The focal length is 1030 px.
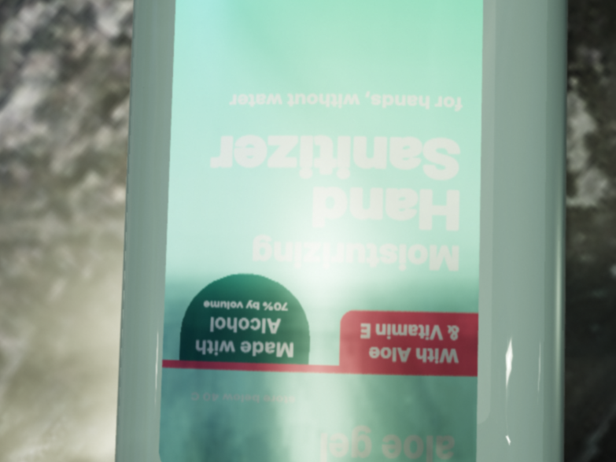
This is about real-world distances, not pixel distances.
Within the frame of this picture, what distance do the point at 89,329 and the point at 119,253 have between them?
0.016m

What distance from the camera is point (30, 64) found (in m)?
0.209

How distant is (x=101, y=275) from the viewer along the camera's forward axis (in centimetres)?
20.5

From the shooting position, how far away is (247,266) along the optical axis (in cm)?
16.2

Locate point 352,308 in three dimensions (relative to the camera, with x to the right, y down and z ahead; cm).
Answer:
(0.7, 1.2, 15.9)

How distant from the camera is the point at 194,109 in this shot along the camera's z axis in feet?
0.547

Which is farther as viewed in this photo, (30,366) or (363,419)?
(30,366)

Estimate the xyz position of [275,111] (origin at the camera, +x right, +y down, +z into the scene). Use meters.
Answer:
(-0.005, -0.019, 0.163)

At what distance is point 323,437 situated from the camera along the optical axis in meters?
0.158

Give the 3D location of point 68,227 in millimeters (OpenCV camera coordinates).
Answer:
(-47, -1, 206)

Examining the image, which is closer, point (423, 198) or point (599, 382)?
point (423, 198)

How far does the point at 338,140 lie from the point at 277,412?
0.142ft

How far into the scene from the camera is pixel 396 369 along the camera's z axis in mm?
158

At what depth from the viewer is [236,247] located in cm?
16.3

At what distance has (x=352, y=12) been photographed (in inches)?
6.40

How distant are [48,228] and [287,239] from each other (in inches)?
2.59

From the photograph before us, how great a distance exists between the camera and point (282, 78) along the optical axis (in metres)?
0.163

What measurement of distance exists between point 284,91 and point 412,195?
2.6 cm

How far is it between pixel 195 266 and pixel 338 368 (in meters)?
0.028

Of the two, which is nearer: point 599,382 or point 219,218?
point 219,218

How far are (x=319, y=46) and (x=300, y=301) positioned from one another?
4.0cm
